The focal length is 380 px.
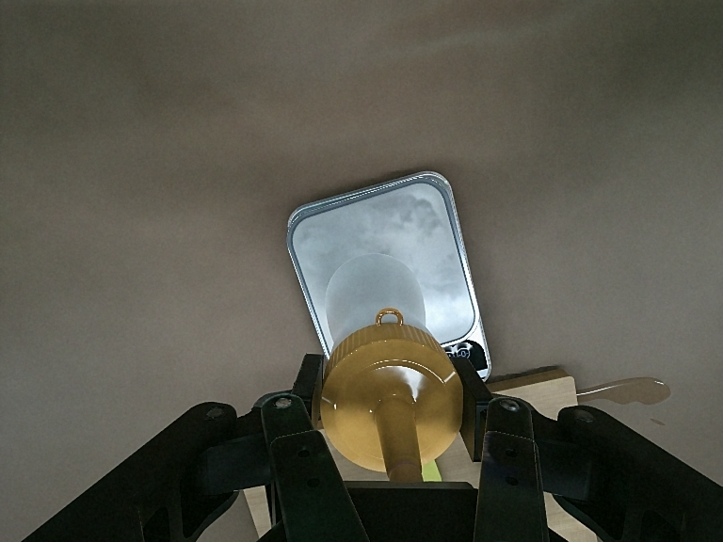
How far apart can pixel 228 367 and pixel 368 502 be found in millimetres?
323

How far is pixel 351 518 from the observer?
0.212ft

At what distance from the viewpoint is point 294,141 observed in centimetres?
33.1

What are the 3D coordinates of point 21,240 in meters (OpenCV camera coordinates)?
(-0.311, -0.028, 0.347)

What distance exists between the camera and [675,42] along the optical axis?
12.46 inches

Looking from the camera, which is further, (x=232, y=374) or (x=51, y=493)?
(x=51, y=493)

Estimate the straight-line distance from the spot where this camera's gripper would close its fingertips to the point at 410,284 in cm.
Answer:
8.3

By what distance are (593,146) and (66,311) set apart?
0.505 metres

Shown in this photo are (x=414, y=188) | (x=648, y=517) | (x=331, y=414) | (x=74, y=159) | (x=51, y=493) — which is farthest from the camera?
(x=51, y=493)

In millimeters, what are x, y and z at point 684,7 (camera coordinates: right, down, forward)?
(265, -217, 311)

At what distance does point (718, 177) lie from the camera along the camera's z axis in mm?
336

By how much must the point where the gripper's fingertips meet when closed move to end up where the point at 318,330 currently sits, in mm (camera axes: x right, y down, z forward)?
(-48, 7, 169)

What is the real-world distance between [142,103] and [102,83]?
0.037 m

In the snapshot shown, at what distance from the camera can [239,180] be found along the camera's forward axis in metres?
0.337

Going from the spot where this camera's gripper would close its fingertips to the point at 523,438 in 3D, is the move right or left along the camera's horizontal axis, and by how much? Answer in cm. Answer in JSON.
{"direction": "right", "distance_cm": 2.6}

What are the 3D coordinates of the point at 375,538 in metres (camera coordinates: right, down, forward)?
(0.002, 0.049, 0.069)

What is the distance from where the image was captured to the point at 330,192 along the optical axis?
0.339 metres

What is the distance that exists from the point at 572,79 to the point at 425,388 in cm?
32.0

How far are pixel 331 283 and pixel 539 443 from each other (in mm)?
174

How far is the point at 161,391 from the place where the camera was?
1.228 feet

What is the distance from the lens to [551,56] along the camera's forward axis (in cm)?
31.8

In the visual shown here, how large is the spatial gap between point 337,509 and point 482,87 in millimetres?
341

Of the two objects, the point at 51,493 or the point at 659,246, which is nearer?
the point at 659,246

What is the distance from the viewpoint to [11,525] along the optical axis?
0.402 metres

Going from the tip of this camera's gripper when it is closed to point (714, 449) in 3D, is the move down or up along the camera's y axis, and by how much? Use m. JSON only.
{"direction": "down", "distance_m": 0.136}

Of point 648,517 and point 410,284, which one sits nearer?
point 648,517

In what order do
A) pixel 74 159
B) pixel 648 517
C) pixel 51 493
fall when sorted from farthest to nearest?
1. pixel 51 493
2. pixel 74 159
3. pixel 648 517
